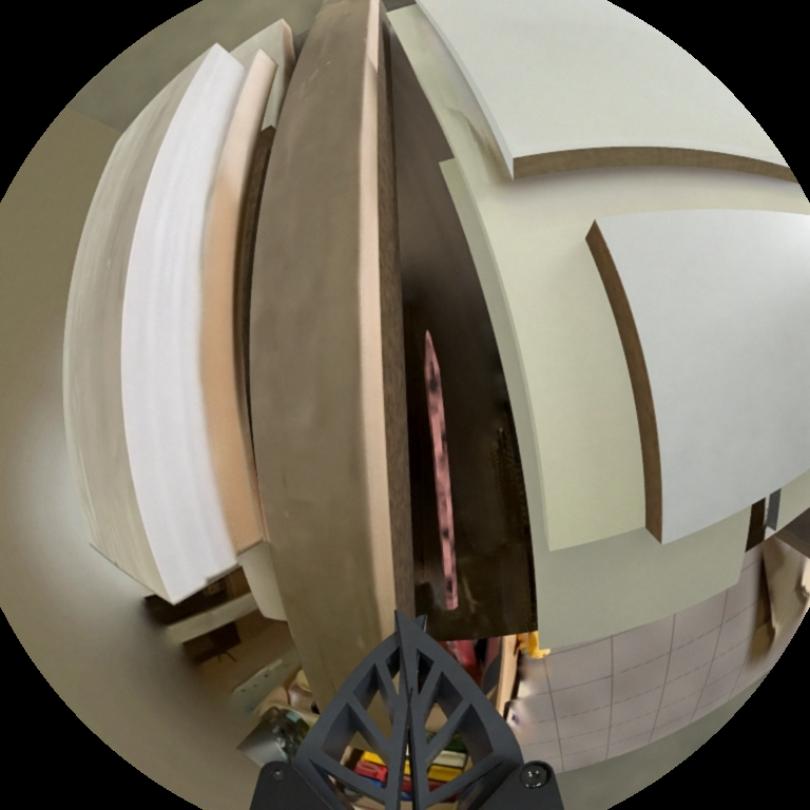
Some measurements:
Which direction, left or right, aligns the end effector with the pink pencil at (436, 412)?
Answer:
Should be right.
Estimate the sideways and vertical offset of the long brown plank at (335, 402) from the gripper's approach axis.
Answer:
It's 2.6 cm to the left and 6.6 cm up in the gripper's frame.
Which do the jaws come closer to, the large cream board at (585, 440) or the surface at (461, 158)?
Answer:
The answer is the large cream board at (585, 440).
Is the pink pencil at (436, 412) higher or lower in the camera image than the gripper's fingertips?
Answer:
In the camera image, the pink pencil at (436, 412) appears higher than the gripper's fingertips.
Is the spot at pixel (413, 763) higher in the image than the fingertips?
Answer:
No.
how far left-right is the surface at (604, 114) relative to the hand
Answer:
About 8.8 cm to the right.
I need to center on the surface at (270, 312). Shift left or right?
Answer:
The surface at (270, 312)? left.
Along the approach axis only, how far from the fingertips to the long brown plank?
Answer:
3.9 cm ahead.
